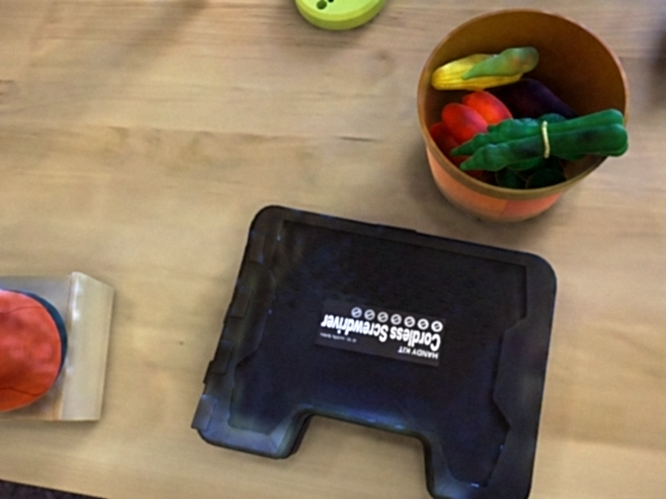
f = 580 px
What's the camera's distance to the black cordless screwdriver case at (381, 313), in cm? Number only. 40.5
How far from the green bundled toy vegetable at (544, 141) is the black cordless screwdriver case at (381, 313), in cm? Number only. 15.4
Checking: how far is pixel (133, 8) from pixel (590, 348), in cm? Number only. 52.3
